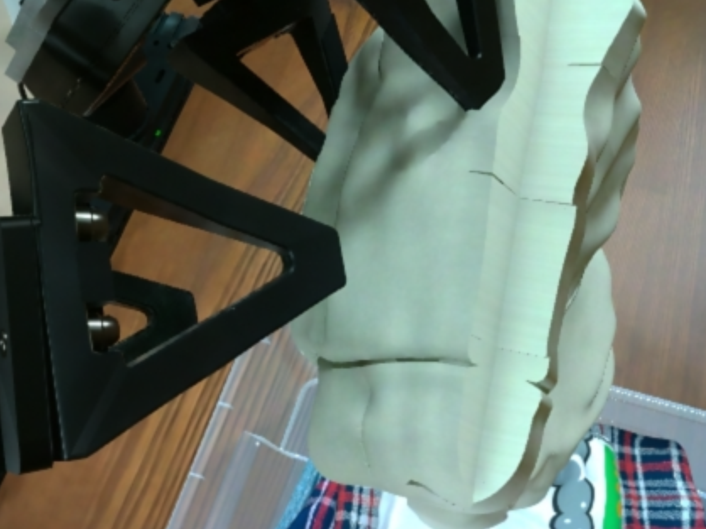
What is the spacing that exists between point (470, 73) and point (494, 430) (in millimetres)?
101

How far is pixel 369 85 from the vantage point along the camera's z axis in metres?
0.311

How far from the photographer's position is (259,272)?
78.6 cm

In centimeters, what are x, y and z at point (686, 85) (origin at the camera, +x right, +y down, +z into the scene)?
(30.6, -16.4, 81.9)

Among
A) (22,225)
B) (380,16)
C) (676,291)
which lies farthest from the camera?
(676,291)

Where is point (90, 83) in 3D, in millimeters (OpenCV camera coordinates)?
(-70, -48, 236)

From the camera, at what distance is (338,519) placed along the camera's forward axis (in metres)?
0.560

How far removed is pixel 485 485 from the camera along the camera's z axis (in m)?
0.237

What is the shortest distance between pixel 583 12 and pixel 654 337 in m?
0.495

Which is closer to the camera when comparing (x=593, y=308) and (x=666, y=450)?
(x=593, y=308)

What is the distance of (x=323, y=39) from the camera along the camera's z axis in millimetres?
331

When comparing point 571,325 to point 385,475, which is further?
point 571,325

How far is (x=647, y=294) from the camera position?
0.739 m

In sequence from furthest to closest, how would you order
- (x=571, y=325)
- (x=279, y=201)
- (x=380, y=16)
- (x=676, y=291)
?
(x=279, y=201) > (x=676, y=291) > (x=571, y=325) > (x=380, y=16)

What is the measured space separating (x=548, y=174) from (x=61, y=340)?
158 mm

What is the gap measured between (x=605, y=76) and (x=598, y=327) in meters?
0.181

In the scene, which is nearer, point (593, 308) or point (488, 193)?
point (488, 193)

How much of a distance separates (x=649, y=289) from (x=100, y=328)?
0.647 meters

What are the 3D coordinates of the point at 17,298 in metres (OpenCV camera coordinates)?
(-0.058, 0.006, 0.154)

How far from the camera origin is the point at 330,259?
20.8cm

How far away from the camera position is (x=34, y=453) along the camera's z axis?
0.151 metres

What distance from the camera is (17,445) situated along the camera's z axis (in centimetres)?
15.1

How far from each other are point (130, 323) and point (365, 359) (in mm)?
553
